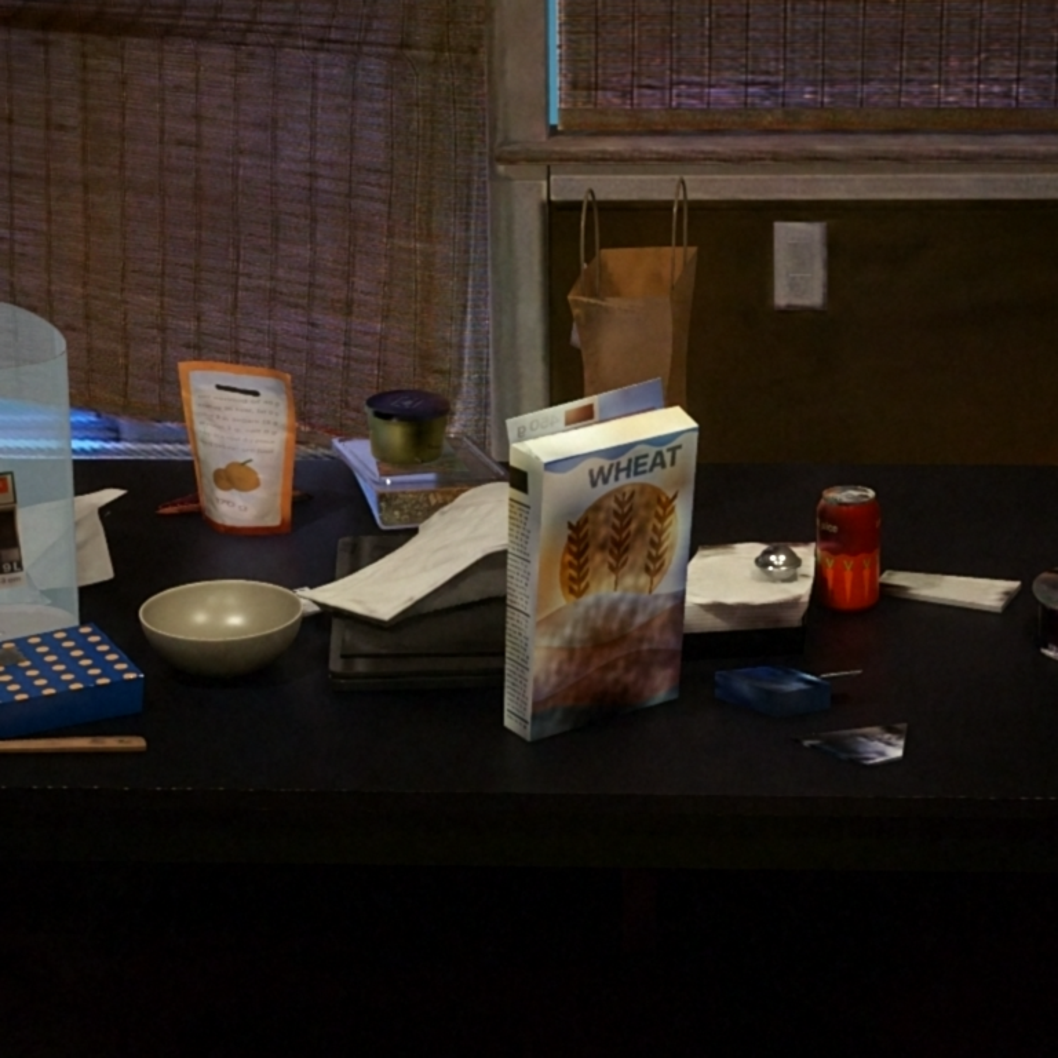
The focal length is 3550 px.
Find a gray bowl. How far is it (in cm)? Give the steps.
Position in the image: (256, 635)
Endpoints: (143, 628), (298, 628)
Span in pixels = 298 - 143 = 155 px
Actual span ≈ 15.5 cm
Distance = focal length × actual span / span in pixels = 3550 × 15.5 / 155 = 355.0 cm
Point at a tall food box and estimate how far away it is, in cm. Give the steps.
Position in the image: (568, 555)
Endpoints: (600, 720), (602, 394)
Span in pixels = √((602 - 600)² + (720 - 394)²) = 326 px
Actual span ≈ 31.9 cm
Distance = focal length × actual span / span in pixels = 3550 × 31.9 / 326 = 347.4 cm
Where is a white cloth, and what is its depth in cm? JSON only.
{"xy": [463, 539], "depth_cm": 369.5}
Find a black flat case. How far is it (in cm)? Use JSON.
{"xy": [424, 679], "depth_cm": 351.6}
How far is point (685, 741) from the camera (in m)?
3.393
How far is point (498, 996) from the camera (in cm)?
452.8
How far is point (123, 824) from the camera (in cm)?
340.6
